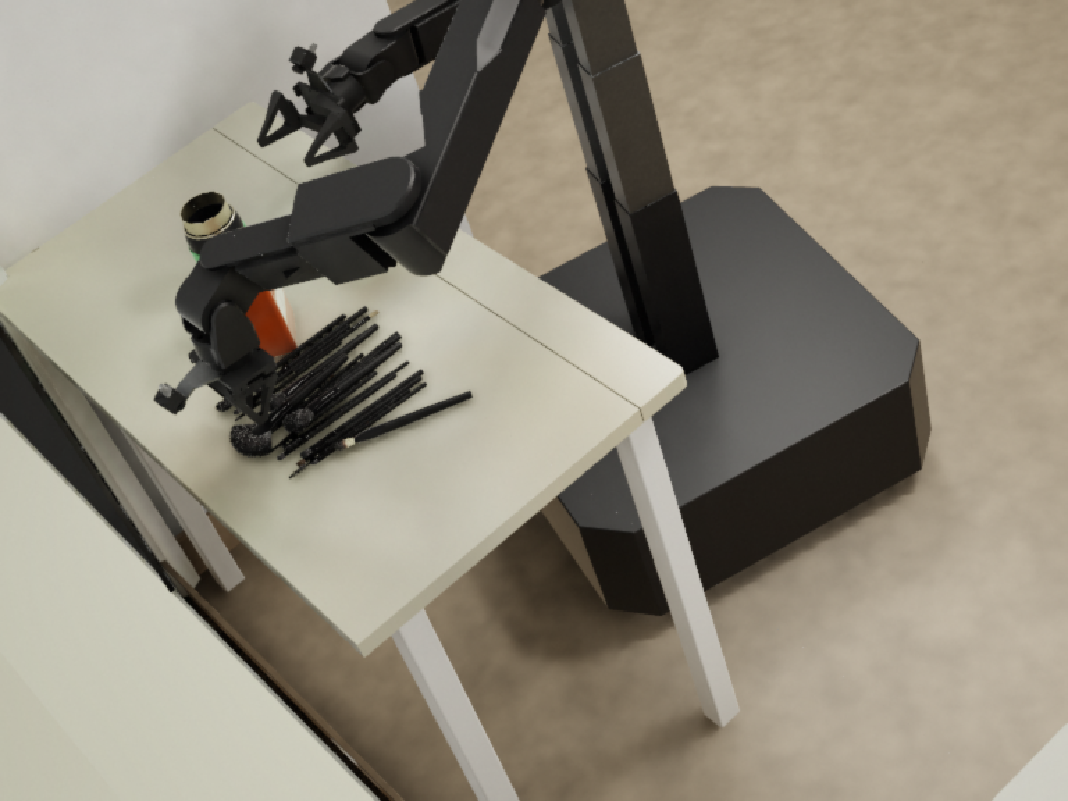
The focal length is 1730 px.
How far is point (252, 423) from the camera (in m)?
2.19
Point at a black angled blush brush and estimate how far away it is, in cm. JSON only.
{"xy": [296, 385], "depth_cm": 219.0}
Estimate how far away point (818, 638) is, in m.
2.64
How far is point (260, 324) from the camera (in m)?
2.22
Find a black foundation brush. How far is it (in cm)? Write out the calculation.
Position in the image: (426, 410)
Endpoints: (335, 448), (471, 393)
Apparent size = √((471 - 335)² + (448 - 393)²) = 147 px
True size ≈ 17.8 cm
Depth = focal length × true size / apparent size = 1730 × 17.8 / 147 = 209.5 cm
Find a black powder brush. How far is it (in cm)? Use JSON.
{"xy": [294, 420], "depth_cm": 213.8}
